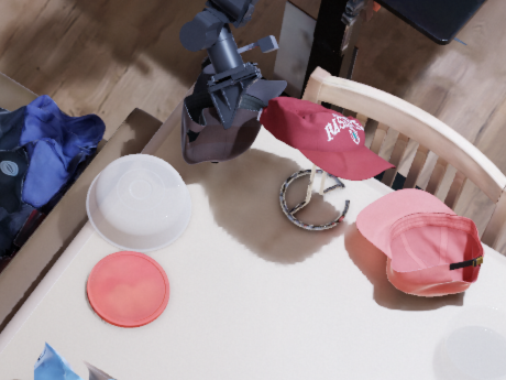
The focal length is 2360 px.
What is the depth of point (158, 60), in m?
5.636
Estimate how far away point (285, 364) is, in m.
4.395
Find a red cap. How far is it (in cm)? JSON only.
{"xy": [338, 155], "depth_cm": 428.7}
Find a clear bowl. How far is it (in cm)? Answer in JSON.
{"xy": [474, 340], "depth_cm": 442.8}
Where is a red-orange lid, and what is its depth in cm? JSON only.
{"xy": [114, 300], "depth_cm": 443.8}
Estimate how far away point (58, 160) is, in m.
4.782
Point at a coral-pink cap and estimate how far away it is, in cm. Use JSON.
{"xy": [421, 262], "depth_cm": 450.6}
